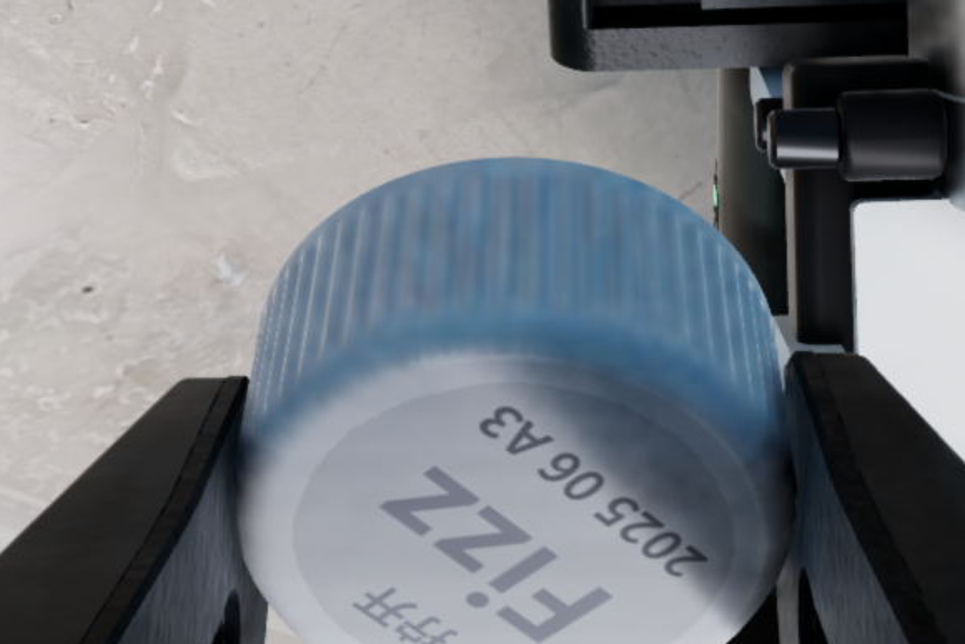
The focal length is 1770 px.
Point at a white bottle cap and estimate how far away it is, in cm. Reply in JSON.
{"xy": [476, 465], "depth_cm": 9.0}
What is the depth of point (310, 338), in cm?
9.0
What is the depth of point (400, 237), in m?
0.093
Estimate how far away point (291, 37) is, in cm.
39.3
